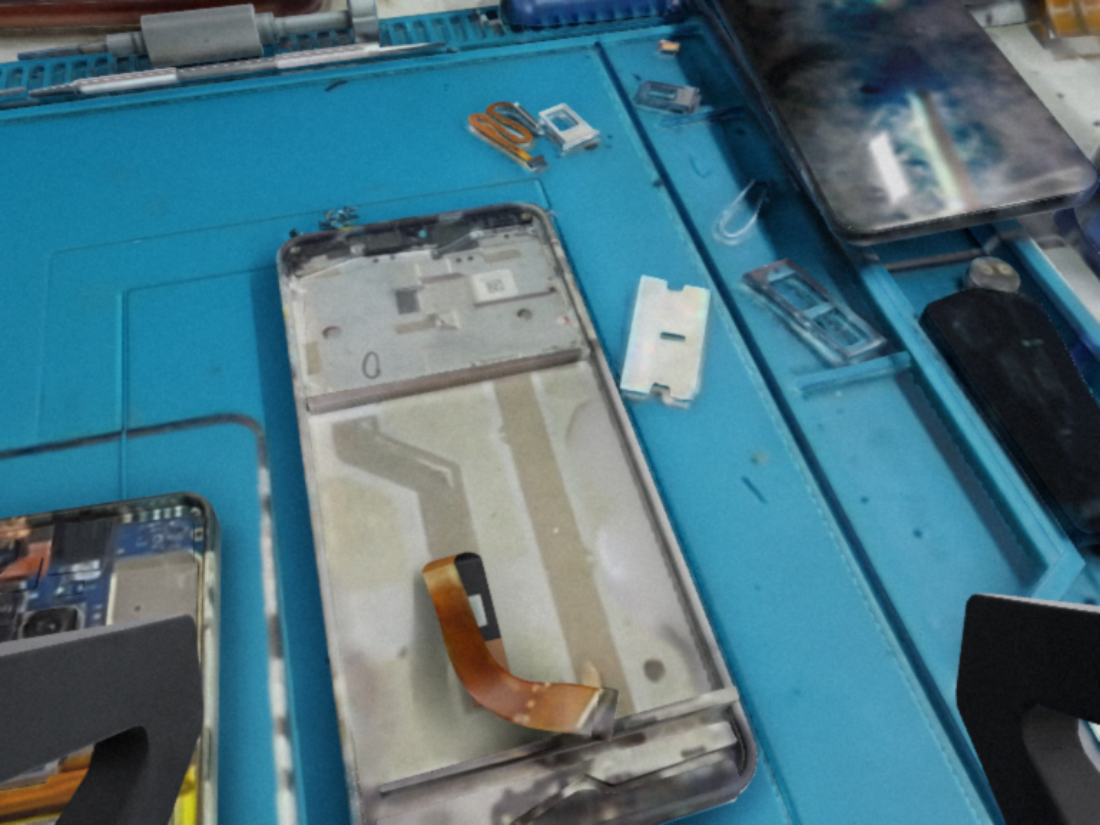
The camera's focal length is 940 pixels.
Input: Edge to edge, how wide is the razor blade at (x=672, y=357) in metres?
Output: 0.019 m
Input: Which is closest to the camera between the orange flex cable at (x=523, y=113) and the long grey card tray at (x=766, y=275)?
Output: The long grey card tray
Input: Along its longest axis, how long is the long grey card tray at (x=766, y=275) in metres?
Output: 0.037 m
